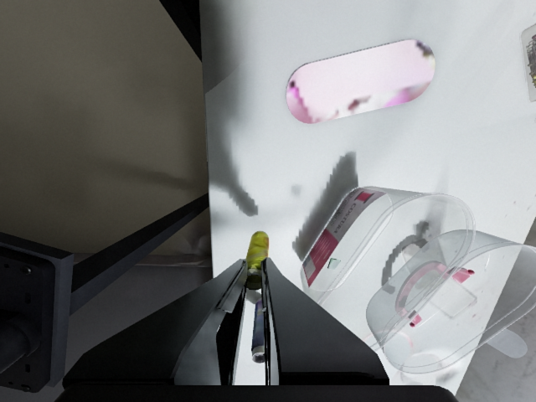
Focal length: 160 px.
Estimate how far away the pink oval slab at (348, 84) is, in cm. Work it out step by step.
Real size ≈ 13.1 cm
Edge pixels: (286, 99), (435, 64)
Size in pixels = √((435 − 286)² + (99 − 64)²) = 153 px
Depth = focal length × real size ÷ size in pixels = 160 × 13.1 ÷ 153 = 13.7 cm
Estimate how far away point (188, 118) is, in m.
0.88
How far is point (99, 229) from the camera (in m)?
1.03
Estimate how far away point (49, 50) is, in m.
0.80
